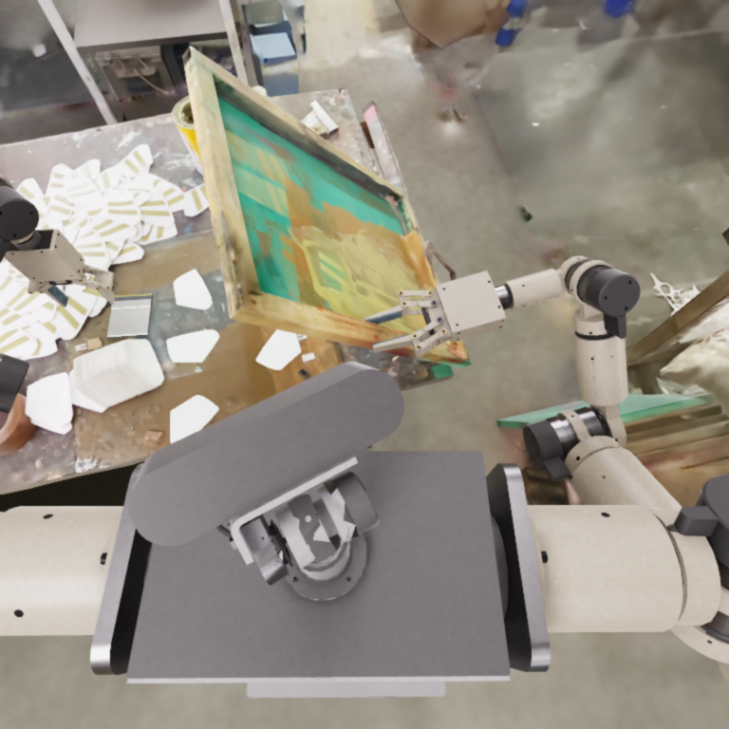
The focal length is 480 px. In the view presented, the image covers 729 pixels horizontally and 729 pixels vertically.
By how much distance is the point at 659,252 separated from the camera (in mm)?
2076

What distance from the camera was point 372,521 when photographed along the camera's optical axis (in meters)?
0.288

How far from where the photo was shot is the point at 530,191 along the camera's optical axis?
7.224 ft

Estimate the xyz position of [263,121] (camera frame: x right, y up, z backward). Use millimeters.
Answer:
(-166, 399, -789)

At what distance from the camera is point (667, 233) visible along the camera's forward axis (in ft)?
6.952

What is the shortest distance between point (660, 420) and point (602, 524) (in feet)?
3.185

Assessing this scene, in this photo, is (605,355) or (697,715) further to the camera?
(697,715)

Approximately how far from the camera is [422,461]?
0.435 m

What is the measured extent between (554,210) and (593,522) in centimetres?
199.8

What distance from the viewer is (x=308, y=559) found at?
0.279 m

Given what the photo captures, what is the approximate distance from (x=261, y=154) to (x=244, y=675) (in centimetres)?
68.0

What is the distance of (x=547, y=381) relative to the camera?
1837 mm

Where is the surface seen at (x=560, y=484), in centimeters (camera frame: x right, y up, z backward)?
(56.4, -34.5, -138.4)

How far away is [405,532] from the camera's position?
1.329 feet

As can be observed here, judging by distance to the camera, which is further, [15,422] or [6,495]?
[6,495]

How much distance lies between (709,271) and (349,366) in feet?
7.622

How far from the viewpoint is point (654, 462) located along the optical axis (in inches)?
48.03

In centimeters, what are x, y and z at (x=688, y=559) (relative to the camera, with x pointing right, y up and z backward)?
(30.0, -18.0, -44.5)

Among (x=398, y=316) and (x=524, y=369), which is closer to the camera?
(x=398, y=316)

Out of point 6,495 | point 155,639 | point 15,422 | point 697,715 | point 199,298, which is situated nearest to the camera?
point 155,639

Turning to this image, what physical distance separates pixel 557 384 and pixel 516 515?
60.03 inches

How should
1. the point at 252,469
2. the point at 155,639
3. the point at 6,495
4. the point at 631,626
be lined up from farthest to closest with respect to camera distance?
the point at 6,495 → the point at 631,626 → the point at 155,639 → the point at 252,469

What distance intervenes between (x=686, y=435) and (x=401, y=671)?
1205 millimetres
